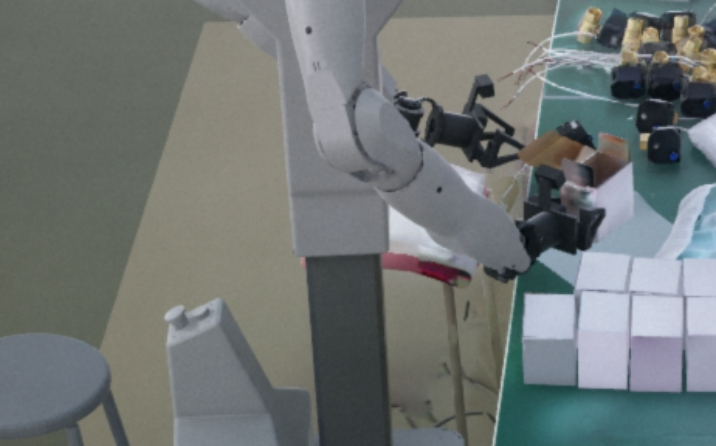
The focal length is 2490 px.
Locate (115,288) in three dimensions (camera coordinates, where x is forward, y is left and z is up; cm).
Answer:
(561.7, 54.6, -14.8)

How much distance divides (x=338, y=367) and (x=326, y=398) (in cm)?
6.5

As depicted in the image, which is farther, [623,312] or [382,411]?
[382,411]

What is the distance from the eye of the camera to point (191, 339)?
4.176 m

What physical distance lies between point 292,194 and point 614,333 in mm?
632

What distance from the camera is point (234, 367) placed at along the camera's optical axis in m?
4.201

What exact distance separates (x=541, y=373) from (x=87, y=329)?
6.446 feet

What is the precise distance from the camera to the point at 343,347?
4161mm

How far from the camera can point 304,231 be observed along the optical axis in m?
4.033

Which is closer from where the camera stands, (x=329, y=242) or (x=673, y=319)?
(x=673, y=319)

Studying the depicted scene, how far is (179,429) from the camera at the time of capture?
4.241m

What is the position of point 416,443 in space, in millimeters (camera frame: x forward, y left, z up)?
(4558, -106, -404)

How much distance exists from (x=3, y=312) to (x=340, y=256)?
166.4 centimetres

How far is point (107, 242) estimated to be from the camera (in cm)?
581.3

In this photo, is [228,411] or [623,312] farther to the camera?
[228,411]

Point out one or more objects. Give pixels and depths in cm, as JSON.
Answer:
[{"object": "closed white box", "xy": [557, 321], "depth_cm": 370.0}]

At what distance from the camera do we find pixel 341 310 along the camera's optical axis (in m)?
4.127

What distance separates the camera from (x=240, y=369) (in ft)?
13.788
